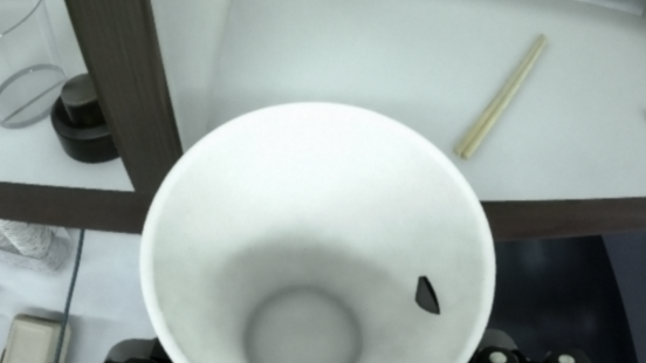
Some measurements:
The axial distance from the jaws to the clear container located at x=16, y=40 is 13.3 centimetres.
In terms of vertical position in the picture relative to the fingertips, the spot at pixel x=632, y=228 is further up.
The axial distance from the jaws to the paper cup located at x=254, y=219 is 1.9 centimetres.
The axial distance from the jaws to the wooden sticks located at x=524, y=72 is 22.2 centimetres.
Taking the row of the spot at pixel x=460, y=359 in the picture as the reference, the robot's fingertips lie above it.
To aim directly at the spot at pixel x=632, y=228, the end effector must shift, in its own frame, down.
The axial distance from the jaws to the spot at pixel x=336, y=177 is 1.6 centimetres.
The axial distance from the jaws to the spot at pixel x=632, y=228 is 13.9 centimetres.
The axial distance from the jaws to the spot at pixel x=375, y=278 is 2.1 centimetres.
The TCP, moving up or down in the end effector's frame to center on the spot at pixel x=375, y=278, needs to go 1.1 centimetres down.
